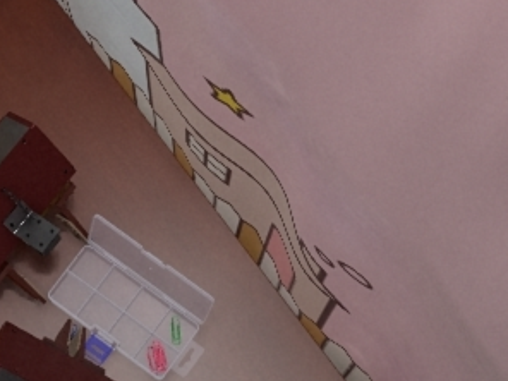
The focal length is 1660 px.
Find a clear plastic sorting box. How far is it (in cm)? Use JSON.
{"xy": [112, 290], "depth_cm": 158.4}
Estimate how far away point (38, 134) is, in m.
1.486
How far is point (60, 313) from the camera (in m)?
1.580
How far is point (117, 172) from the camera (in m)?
1.615
